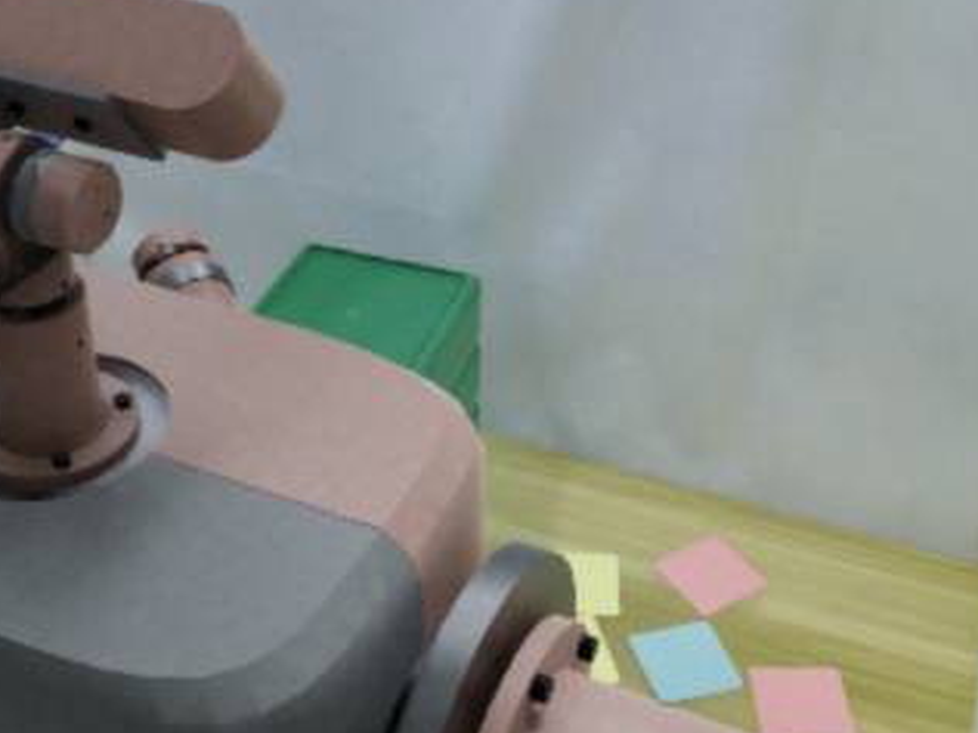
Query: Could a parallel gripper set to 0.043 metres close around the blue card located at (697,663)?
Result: no
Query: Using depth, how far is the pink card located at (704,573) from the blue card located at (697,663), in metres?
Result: 0.11
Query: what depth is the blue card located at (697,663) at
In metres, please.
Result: 1.34
